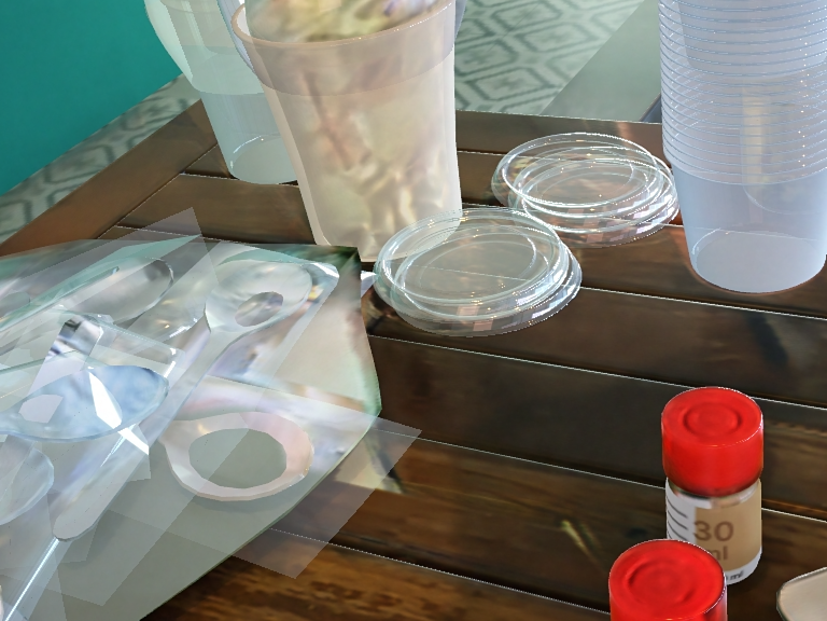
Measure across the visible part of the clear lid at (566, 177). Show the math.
Real size: about 6.9 cm
Opposite edges: (492, 177), (663, 177)
Apparent size = 663 - 492 = 171 px
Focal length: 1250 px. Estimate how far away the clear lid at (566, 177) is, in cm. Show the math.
Depth = focal length * real size / apparent size = 1250 * 6.9 / 171 = 50.4 cm
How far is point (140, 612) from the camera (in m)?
0.36
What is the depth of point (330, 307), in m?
0.47
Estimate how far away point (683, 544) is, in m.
0.28
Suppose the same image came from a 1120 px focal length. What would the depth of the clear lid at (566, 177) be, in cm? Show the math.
Depth = focal length * real size / apparent size = 1120 * 6.9 / 171 = 45.2 cm
